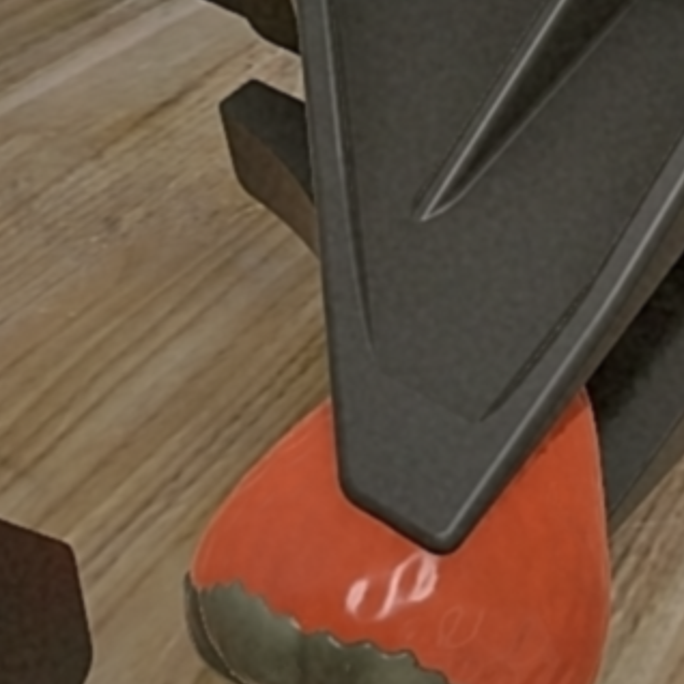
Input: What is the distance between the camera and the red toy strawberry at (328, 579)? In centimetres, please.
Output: 10.0 cm
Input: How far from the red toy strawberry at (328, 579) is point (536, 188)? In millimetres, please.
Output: 46 mm
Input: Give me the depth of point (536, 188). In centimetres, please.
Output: 11.9 cm
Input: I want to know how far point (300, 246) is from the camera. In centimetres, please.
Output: 37.3 cm
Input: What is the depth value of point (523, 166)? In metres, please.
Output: 0.121 m
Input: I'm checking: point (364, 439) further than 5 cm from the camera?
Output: Yes
